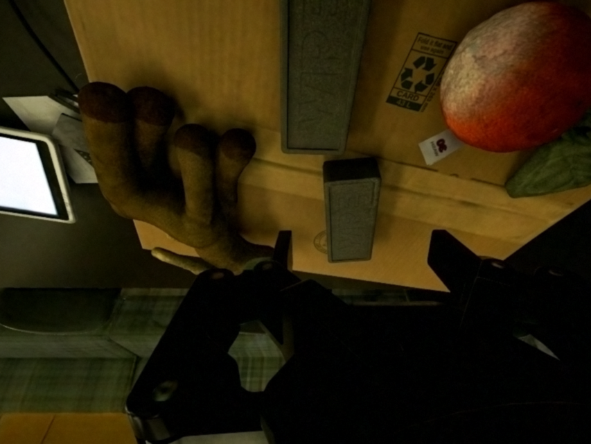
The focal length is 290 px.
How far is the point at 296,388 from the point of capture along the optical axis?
6.7cm

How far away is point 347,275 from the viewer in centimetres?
41.3

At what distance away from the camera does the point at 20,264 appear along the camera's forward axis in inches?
37.32

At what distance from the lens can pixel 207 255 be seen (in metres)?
0.29

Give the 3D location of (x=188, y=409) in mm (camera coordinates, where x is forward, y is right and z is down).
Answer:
(64, -23, 40)

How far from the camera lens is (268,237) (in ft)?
1.16

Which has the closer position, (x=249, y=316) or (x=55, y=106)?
(x=249, y=316)

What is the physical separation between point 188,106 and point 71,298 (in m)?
1.27

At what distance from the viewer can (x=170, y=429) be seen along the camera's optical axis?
63 mm

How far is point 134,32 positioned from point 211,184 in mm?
111

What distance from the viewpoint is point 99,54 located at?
0.21 metres

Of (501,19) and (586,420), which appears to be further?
(501,19)

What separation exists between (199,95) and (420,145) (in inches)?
6.59

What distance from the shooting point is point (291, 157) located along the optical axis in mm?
263

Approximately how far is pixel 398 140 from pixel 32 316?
1457 millimetres

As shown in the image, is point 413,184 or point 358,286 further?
point 358,286

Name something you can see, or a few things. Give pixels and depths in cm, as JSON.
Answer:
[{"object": "dark grey block", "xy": [329, 64], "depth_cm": 17.7}, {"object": "brown plush toy", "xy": [131, 133], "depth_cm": 22.2}, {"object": "tablet", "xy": [7, 173], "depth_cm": 57.8}]

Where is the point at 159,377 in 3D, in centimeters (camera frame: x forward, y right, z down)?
(6.9, -3.1, 3.6)
